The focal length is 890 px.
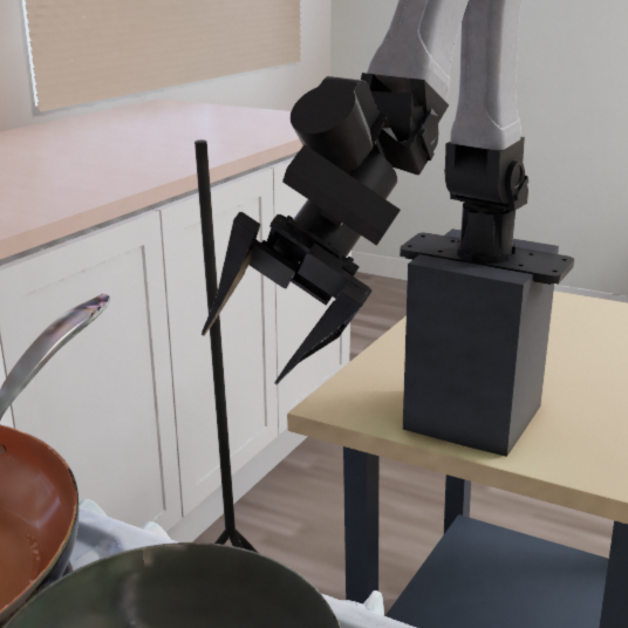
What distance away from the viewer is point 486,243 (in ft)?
3.37

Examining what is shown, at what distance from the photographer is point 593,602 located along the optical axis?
1.52m

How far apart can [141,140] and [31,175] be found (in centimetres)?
41.0

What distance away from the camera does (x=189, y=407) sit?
200.1 centimetres

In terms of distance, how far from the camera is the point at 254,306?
2.20 m

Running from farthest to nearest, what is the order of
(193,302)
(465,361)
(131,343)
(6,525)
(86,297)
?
1. (193,302)
2. (131,343)
3. (86,297)
4. (465,361)
5. (6,525)

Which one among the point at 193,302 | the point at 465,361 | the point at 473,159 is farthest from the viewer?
the point at 193,302

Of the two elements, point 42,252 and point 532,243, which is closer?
point 532,243

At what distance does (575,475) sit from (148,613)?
617 mm

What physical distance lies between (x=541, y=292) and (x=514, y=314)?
8.2 centimetres

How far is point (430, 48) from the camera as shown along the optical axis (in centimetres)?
79.6

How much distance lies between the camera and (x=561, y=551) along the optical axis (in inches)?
65.27

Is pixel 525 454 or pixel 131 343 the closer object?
pixel 525 454

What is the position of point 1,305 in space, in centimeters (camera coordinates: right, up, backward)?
(-50.8, 1.4, -145.9)

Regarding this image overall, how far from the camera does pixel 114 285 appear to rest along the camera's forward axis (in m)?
1.71

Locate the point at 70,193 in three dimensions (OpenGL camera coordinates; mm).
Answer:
(-459, 226, -1701)

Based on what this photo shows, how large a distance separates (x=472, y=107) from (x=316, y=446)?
1.74 m

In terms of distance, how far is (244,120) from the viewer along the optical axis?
2.46 meters

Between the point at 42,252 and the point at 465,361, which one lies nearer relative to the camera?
the point at 465,361

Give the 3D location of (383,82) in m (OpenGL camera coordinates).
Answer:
(0.065, 0.214, -0.830)

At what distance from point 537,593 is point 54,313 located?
0.99 metres

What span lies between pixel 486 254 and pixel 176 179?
0.94 metres

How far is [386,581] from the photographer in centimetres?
200.8
